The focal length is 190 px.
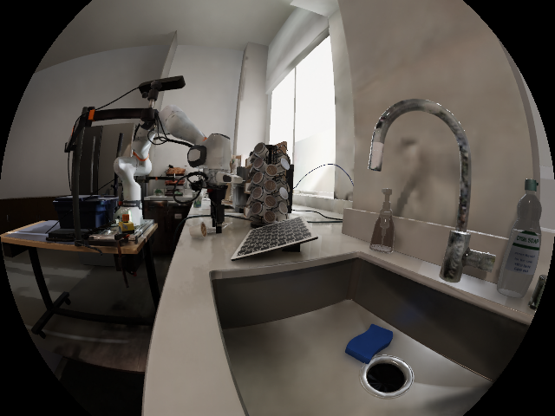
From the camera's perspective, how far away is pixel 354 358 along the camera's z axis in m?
0.295

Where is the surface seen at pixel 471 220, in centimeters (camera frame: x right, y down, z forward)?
(46.5, 3.0, 29.2)

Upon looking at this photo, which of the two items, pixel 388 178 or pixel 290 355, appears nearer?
pixel 290 355

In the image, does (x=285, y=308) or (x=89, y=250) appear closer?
(x=285, y=308)

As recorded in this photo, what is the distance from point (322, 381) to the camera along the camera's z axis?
0.243m

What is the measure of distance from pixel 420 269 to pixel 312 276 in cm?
27.2

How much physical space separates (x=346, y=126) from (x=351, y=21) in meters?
0.799

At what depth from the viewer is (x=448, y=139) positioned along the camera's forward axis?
33.6 cm

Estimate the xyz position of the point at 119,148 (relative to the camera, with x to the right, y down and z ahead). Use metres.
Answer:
(-1.131, -0.425, 0.999)

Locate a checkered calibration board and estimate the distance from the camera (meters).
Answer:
[273, 239], 0.479 meters

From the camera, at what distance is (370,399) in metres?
0.182

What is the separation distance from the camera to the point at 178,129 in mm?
682

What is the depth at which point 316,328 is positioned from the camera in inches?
16.00

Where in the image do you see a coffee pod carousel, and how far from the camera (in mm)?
(267, 146), 744 mm

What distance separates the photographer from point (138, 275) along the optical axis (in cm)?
174.4

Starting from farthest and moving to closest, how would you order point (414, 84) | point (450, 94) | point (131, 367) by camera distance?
point (131, 367)
point (414, 84)
point (450, 94)

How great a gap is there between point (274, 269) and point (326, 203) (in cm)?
118.9

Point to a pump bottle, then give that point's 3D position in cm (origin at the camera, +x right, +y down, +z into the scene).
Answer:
(382,234), at (29.5, 7.4, 47.9)

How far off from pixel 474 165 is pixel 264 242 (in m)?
0.573

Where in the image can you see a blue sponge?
(375, 335)

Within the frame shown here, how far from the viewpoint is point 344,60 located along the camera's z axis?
118.6 centimetres
